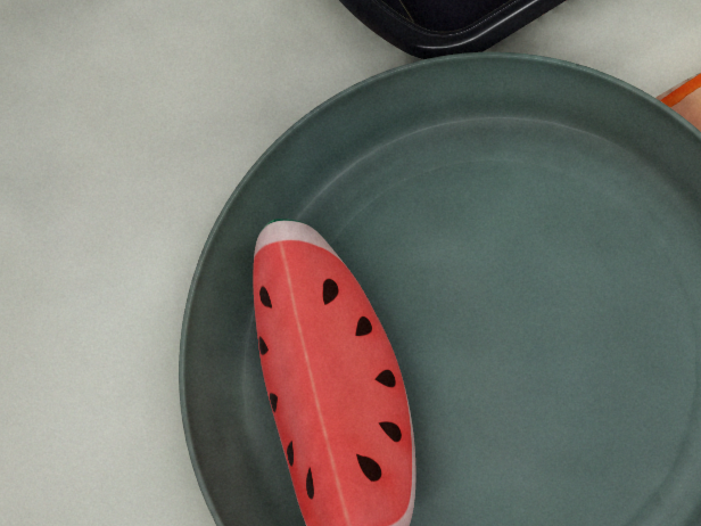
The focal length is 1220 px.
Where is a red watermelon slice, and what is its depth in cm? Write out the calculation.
Location: (346, 400)
Endpoints: (268, 395), (398, 363)
Size in pixels = sqrt((398 - 268)**2 + (395 - 363)**2) = 134 px
Actual size ~ 5.3 cm
Distance from the camera = focal length * actual size / size in pixels = 1220 * 5.3 / 134 = 48.3 cm
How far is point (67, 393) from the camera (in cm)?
53.8
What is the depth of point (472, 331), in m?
0.517
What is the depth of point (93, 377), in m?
0.538
